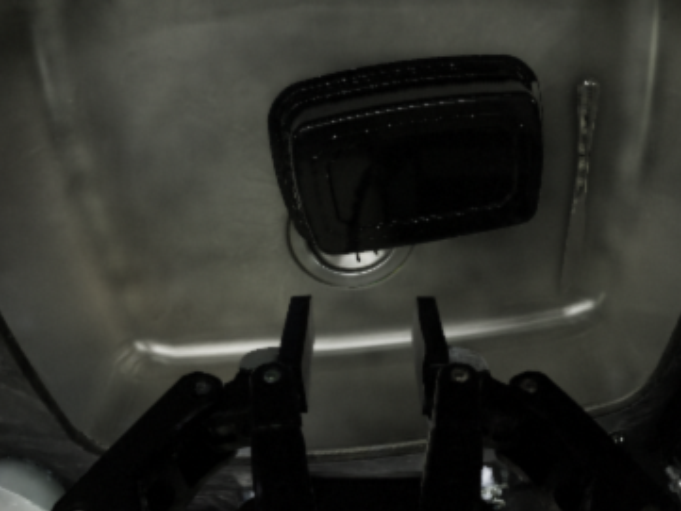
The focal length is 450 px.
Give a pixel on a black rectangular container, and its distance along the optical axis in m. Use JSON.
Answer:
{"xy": [440, 151], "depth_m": 0.304}

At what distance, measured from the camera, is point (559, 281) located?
43.4 cm

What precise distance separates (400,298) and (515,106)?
21.9cm

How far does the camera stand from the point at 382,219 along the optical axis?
13.09 inches

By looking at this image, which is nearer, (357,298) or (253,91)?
(253,91)

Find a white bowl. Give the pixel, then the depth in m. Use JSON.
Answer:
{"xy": [27, 483], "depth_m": 0.312}

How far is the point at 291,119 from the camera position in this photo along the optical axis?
0.311 meters

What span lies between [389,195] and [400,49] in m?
0.112

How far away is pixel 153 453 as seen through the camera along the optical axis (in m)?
0.091

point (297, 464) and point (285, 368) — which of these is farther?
point (285, 368)

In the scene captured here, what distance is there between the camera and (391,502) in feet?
0.272

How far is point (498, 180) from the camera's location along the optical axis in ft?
1.039

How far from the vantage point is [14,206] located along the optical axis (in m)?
0.277

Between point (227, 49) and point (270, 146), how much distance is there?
0.275 feet

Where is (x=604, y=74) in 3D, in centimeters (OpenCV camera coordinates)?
(22.6, -15.5, 31.7)

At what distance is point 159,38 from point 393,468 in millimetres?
394

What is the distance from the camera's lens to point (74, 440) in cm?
32.8

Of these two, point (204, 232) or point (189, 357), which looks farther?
point (189, 357)

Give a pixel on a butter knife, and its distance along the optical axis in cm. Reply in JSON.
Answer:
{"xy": [591, 98], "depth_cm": 31.9}

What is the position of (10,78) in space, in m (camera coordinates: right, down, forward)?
(-0.250, -0.131, 0.256)
